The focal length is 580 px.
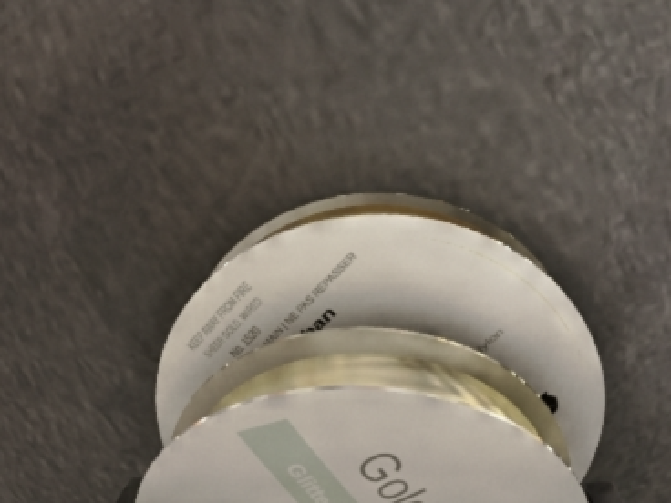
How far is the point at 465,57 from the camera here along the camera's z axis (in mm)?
116

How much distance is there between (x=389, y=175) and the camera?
12.5 centimetres

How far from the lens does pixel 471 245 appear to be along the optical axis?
0.353ft

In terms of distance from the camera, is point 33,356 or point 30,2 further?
point 33,356

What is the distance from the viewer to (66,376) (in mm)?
153

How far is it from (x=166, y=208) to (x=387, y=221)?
56 millimetres

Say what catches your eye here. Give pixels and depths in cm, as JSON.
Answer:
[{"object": "smaller white ribbon spool", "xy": [383, 496], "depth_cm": 8.6}]

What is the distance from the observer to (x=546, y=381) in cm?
11.5

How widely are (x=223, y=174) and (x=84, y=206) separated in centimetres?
3.8

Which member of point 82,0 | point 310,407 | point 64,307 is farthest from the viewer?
point 64,307

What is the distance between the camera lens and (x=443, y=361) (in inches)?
3.87

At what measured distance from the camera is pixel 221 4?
0.385 ft

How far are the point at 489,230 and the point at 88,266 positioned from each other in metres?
0.10

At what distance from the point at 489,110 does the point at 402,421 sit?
0.231 feet

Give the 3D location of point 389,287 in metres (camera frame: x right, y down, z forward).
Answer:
(0.010, 0.007, 0.111)

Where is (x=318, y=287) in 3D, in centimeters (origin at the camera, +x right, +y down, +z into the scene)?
(-0.3, 0.7, 11.2)

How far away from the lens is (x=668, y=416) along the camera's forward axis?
139 millimetres

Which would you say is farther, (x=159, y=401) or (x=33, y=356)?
(x=33, y=356)
